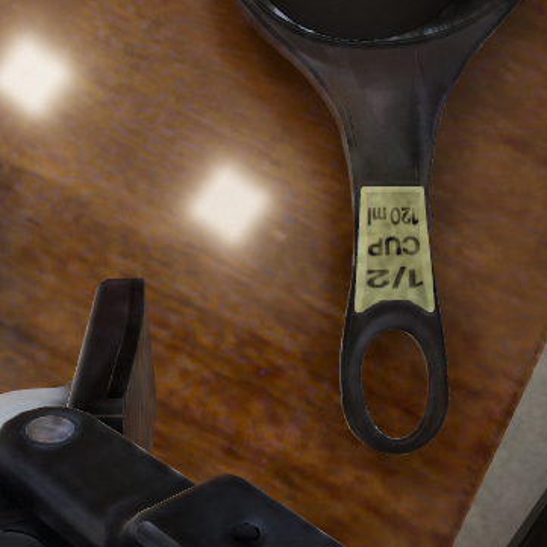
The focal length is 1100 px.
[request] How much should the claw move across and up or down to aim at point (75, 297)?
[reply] 0.070 meters to the left and 0.047 meters down, then it's aligned.
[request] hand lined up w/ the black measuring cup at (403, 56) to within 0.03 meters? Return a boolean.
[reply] True
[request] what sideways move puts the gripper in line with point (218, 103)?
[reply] My estimate is 0.034 meters to the left.
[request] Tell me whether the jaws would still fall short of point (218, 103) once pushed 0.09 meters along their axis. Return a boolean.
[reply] True
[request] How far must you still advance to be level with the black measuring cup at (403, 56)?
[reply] Roughly 0.083 meters.
